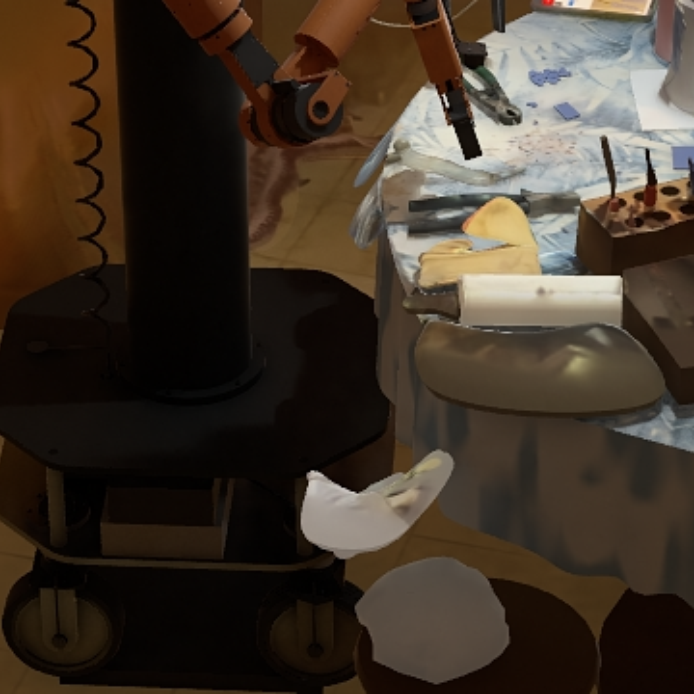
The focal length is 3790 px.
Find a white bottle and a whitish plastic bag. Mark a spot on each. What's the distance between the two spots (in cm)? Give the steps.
White bottle: pixel (480, 293), depth ≈ 425.5 cm
Whitish plastic bag: pixel (401, 608), depth ≈ 420.5 cm
Offset across the image ≈ 36.1 cm
Depth offset = 425.5 - 420.5 = 5.0 cm
Distance = √(offset across the image² + depth offset²) = √(36.1² + 5.0²) = 36.4 cm
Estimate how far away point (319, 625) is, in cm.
483.2
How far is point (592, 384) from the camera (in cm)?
413.8
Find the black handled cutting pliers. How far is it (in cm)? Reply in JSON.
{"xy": [533, 201], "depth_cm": 446.8}
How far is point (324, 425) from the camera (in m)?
4.73
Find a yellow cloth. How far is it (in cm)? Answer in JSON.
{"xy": [521, 263], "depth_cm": 432.7}
